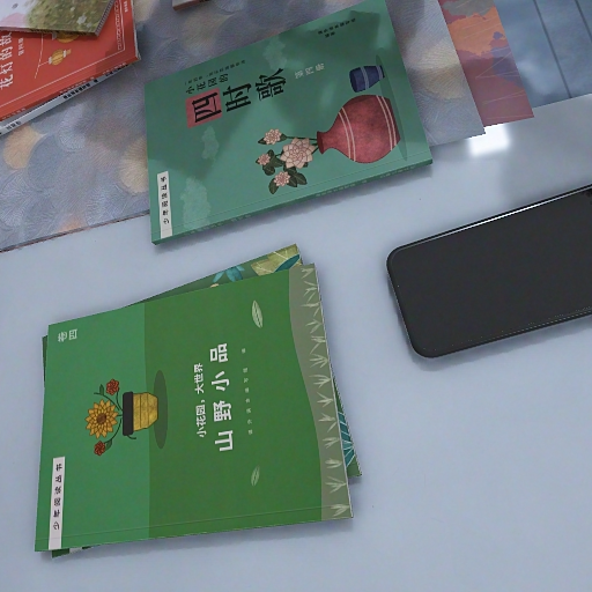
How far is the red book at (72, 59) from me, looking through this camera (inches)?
19.3 inches

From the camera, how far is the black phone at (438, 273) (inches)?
12.7 inches

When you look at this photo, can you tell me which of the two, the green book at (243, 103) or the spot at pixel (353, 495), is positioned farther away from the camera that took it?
The green book at (243, 103)

